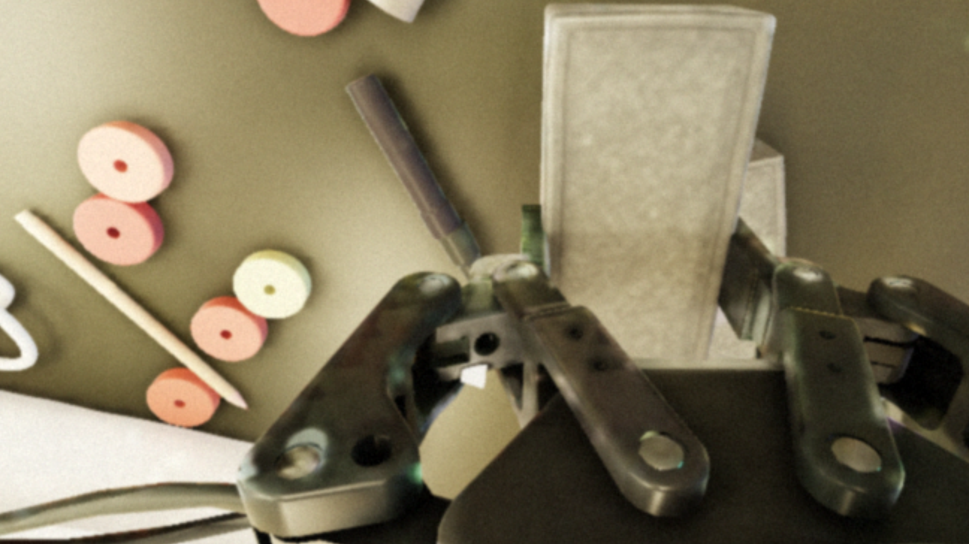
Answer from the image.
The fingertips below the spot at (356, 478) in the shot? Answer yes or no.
No.
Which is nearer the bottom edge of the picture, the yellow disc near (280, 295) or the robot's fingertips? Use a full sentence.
The yellow disc near (280, 295) is nearer the bottom of the picture than the robot's fingertips.
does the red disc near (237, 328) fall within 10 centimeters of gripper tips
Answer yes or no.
no
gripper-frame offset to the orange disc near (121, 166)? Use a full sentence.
Move 21.6 centimeters to the left, 1.2 centimeters down and 9.6 centimeters forward.
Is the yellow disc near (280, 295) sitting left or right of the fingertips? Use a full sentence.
Relative to my fingers, the yellow disc near (280, 295) is on my left.
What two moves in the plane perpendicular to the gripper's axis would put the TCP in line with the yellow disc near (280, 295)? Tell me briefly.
You'd move 15.6 centimeters to the left and 8.2 centimeters down.
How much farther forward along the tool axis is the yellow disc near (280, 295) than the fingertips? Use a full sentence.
Measured along the approach axis, the fingertips are short of the yellow disc near (280, 295) by 9.5 centimeters.
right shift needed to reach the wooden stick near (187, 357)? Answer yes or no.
no
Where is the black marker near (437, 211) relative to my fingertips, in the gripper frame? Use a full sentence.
Move the gripper 7.0 centimeters to the left, 3.3 centimeters down and 9.2 centimeters forward.
